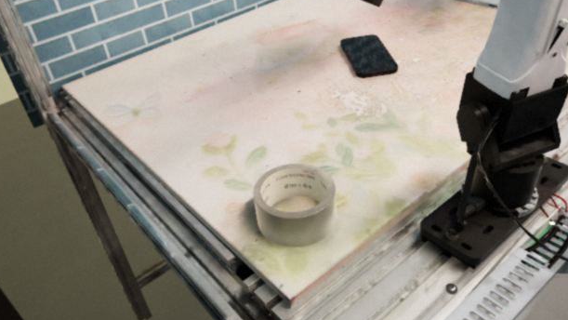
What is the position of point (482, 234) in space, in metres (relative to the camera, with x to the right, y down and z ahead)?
(0.204, 0.077, 0.490)

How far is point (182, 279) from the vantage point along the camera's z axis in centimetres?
58.0

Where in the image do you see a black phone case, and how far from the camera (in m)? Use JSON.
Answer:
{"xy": [358, 73], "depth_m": 0.821}

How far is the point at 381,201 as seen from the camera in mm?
576

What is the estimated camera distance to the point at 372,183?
603 mm

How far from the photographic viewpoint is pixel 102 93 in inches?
34.19

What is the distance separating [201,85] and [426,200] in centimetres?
46.7

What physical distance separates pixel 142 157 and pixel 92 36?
391 mm

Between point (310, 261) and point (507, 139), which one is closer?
point (507, 139)

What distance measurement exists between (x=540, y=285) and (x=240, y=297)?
0.995ft

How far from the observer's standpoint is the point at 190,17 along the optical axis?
1060 mm

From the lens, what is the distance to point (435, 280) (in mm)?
479

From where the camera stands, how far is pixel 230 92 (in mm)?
826

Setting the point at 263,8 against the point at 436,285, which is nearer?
the point at 436,285

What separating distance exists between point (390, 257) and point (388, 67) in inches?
16.58

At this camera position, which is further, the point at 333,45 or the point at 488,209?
the point at 333,45

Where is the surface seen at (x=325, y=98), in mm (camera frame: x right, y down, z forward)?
(70, -104, 781)

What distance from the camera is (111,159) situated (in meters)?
0.751
